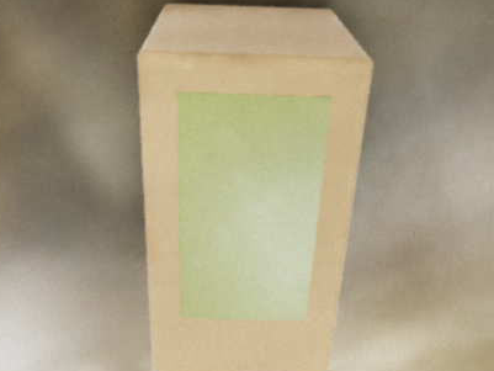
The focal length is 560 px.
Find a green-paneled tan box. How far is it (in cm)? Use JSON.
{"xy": [232, 249], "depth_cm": 16.6}
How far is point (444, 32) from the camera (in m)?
0.203
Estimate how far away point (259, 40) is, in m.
0.154
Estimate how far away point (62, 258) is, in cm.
24.9
